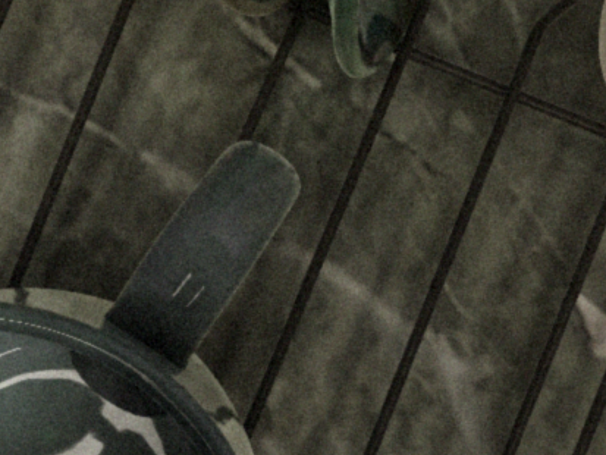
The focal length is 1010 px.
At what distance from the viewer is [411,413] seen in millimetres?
260

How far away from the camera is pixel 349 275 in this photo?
260 mm

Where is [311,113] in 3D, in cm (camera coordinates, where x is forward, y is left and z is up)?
(26.2, -0.2, 2.9)

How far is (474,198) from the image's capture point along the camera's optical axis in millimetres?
236

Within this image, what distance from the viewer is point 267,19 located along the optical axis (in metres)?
0.26

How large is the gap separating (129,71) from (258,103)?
0.144 ft

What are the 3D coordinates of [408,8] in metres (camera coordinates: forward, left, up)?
(0.244, -0.024, 0.051)

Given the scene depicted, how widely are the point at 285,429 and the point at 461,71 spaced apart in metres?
0.10

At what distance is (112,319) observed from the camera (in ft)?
0.52

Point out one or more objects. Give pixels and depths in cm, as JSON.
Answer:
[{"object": "dark wire dish rack", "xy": [531, 41], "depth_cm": 24.0}]

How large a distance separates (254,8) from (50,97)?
0.240 ft

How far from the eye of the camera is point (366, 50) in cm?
21.0

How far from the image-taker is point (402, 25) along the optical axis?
0.24m

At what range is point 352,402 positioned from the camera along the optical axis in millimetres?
258
